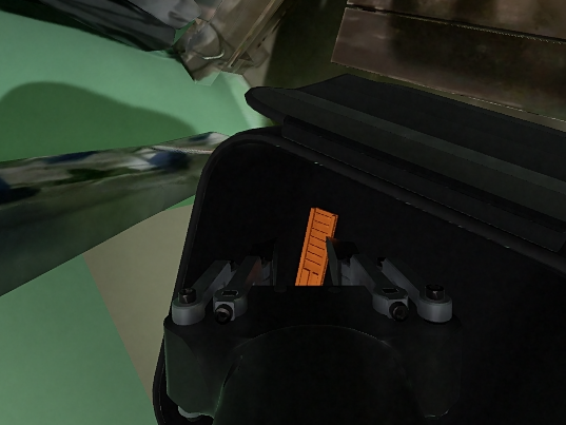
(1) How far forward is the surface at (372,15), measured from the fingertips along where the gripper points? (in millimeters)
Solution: 356 mm
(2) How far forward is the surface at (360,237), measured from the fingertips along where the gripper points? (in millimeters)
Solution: 17 mm
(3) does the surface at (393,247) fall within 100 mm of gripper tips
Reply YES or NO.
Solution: YES
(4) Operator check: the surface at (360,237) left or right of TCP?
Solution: right
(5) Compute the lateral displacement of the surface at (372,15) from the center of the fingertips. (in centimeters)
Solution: 11.3 cm to the right
